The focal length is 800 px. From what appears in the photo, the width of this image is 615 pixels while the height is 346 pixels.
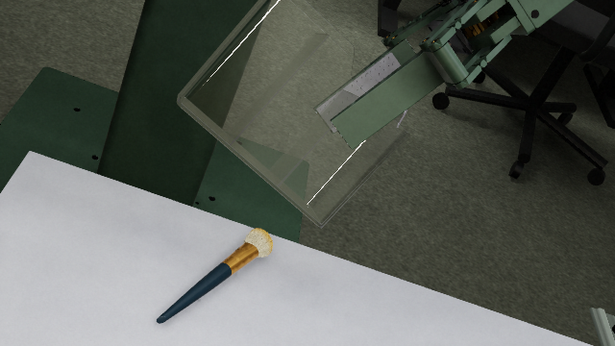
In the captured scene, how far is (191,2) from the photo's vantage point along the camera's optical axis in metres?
0.970

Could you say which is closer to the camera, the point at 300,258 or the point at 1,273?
the point at 1,273

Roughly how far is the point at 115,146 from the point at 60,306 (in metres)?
0.420

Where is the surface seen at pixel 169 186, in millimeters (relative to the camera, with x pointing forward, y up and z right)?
(1133, -20, -196)

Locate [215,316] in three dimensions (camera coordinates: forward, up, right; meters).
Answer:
(0.772, -0.139, -0.089)

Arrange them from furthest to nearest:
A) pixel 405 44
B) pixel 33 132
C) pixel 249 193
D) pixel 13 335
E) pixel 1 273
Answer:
pixel 249 193
pixel 33 132
pixel 1 273
pixel 13 335
pixel 405 44

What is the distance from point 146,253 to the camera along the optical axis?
80.3 centimetres

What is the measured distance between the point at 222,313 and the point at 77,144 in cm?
69.0

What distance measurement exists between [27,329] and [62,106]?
817mm

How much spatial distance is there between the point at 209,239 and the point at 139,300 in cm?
12.4

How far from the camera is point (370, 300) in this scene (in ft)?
2.865

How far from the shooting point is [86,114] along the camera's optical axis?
1.437 m

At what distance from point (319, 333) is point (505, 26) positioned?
0.414 m

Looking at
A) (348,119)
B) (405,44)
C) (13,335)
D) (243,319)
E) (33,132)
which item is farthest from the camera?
(33,132)

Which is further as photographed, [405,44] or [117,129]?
[117,129]

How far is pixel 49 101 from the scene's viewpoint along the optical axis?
142.8 cm

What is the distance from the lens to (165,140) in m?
1.089

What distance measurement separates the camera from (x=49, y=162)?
2.801 feet

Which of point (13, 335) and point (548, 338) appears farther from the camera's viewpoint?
point (548, 338)

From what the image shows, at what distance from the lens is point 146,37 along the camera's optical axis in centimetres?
100.3

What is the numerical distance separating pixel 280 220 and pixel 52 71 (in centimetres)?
52.1

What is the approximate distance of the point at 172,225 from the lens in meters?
0.849

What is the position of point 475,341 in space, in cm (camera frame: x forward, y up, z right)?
(88.4, -18.7, 18.6)
